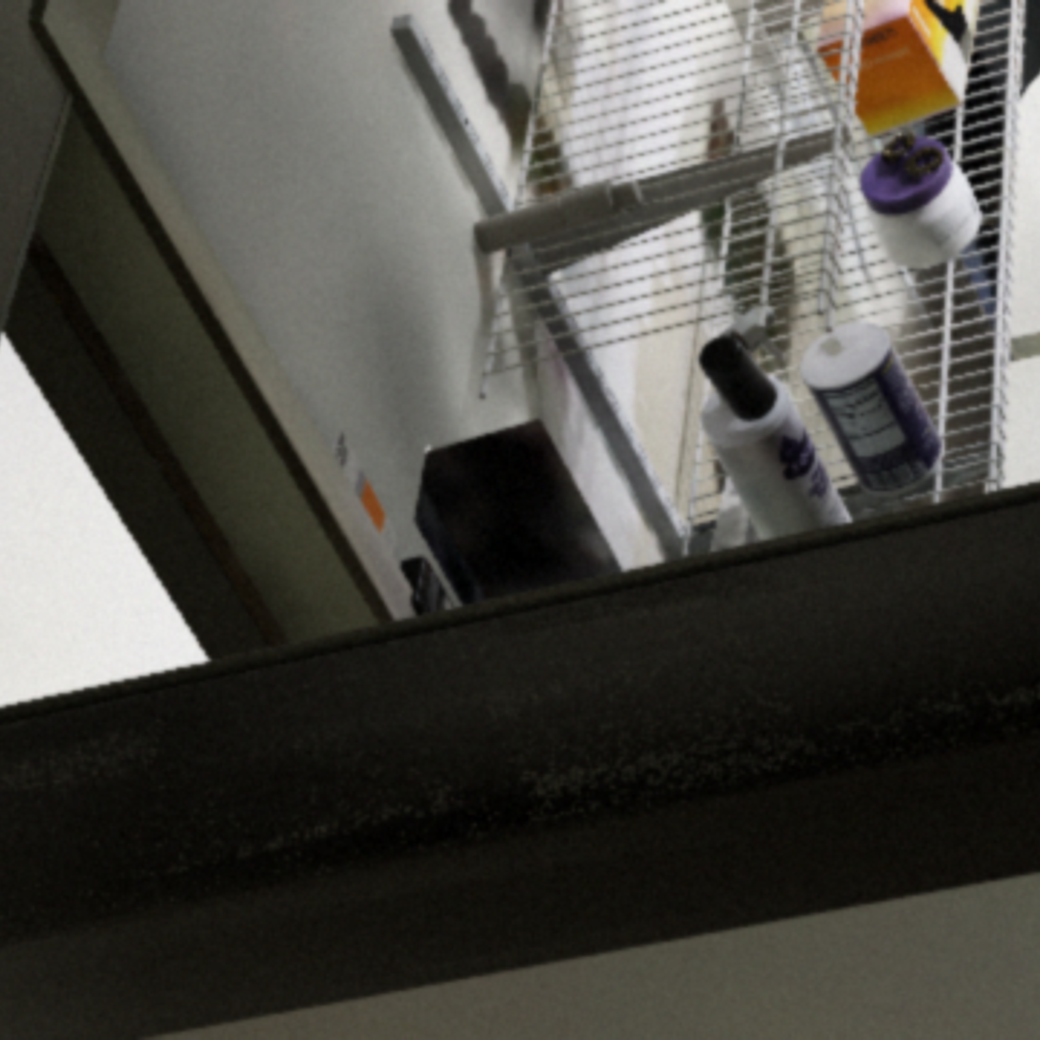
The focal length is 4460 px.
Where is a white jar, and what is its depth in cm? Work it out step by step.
Pixel: (928, 238)
Edges: (881, 246), (976, 198)
Apparent size = √((976 − 881)² + (246 − 198)²) = 106 px
Actual size ≈ 10.0 cm
Depth = focal length × actual size ÷ apparent size = 4460 × 10.0 ÷ 106 = 420.8 cm
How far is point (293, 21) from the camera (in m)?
3.538
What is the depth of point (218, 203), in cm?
330.6
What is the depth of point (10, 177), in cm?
297.5
